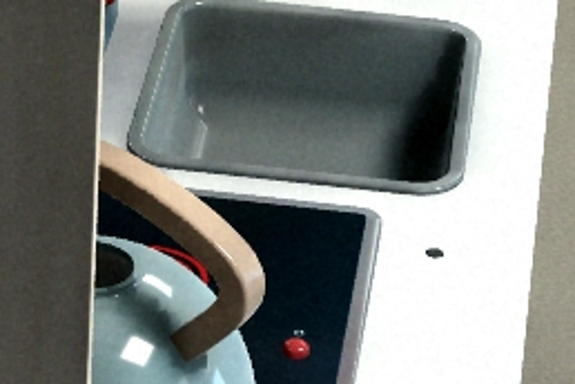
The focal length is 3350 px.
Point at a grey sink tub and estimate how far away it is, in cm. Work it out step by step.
Location: (408, 103)
Edge pixels: (144, 76), (472, 112)
Size in pixels = √((472 − 144)² + (112 − 76)²) = 330 px
Actual size ≈ 14.8 cm
Distance from the camera = focal length × actual size / size in pixels = 3350 × 14.8 / 330 = 150.2 cm
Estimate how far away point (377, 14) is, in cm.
157.5
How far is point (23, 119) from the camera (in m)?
1.09
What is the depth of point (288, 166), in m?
1.57
